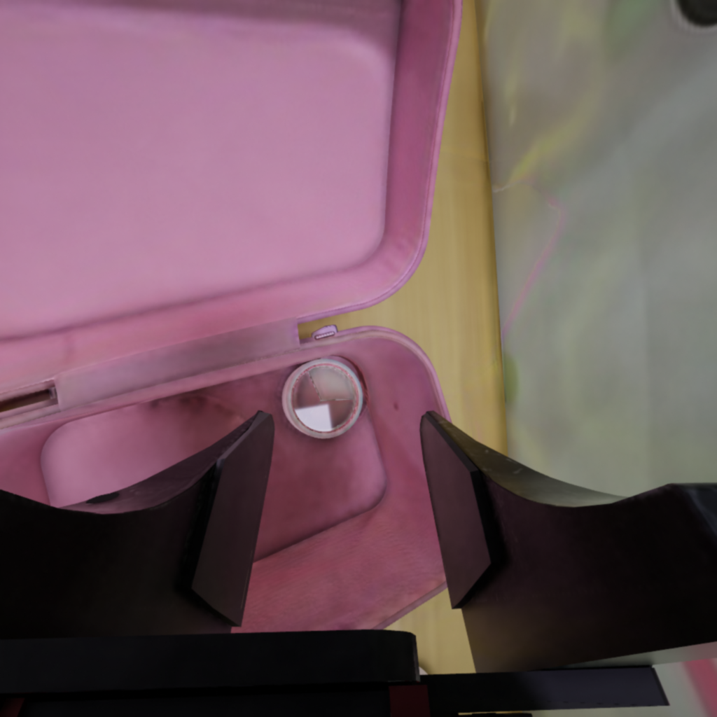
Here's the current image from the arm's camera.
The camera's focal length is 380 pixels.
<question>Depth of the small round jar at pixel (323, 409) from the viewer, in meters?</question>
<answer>About 0.23m</answer>
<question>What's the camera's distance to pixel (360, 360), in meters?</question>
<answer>About 0.24m</answer>
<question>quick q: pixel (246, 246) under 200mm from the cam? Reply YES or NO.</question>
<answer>YES</answer>
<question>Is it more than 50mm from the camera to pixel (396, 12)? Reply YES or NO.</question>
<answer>YES</answer>
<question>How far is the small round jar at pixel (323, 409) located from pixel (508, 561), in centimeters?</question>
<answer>About 16cm</answer>
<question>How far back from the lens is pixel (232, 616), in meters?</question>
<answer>About 0.10m</answer>
